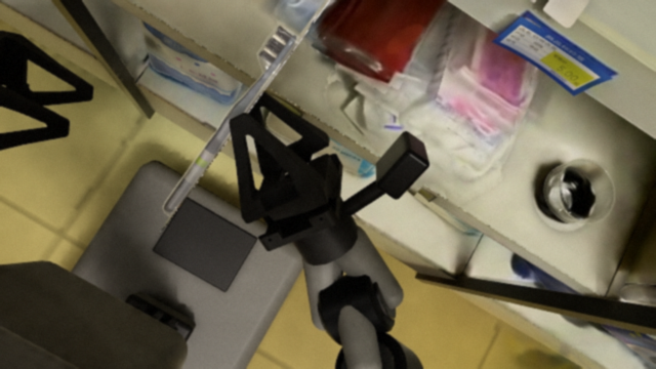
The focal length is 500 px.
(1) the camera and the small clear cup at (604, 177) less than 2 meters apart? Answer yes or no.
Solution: yes
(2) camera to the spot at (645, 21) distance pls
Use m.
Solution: approximately 0.275 meters
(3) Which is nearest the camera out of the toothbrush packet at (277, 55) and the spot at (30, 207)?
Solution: the toothbrush packet at (277, 55)
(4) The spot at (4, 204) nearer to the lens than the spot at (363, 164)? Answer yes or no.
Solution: no
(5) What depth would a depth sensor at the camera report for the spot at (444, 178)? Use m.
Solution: approximately 0.694 meters
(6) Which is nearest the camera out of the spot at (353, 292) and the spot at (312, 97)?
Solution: the spot at (353, 292)
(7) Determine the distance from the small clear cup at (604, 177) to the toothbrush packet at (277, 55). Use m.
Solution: approximately 0.559 meters
